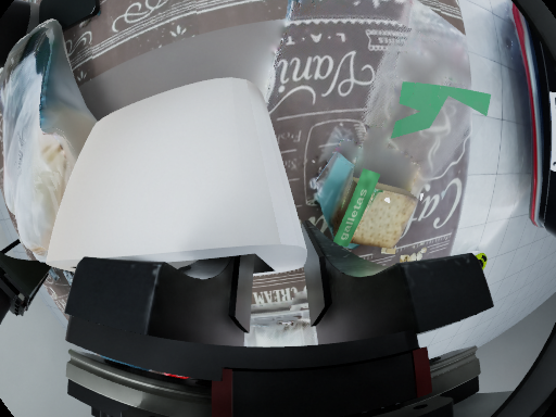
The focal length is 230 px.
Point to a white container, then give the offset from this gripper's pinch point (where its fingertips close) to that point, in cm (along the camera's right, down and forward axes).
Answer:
(182,189), offset (-3.3, -1.3, -6.5)

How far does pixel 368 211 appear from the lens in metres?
0.188

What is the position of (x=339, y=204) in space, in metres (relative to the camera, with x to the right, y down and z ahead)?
(0.056, -0.003, 0.206)

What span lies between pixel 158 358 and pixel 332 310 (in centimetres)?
6.7

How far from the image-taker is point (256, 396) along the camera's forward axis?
23 millimetres

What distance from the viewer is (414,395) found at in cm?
2.1

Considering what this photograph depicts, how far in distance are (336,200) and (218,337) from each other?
166 mm

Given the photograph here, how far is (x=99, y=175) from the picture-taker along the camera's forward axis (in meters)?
0.087

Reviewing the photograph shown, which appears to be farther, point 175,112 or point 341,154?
point 341,154

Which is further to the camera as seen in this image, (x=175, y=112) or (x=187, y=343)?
(x=175, y=112)

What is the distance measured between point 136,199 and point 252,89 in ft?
0.260

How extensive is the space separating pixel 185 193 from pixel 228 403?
0.220 ft

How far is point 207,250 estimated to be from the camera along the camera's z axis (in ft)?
0.226

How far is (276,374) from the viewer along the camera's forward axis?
25 mm

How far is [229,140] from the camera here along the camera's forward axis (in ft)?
0.285

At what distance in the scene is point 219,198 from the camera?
0.246 feet

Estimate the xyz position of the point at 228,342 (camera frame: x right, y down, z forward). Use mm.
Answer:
(-18, 49, 74)

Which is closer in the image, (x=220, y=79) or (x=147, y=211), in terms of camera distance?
(x=147, y=211)

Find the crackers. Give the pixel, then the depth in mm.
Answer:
[416,147], 165 mm
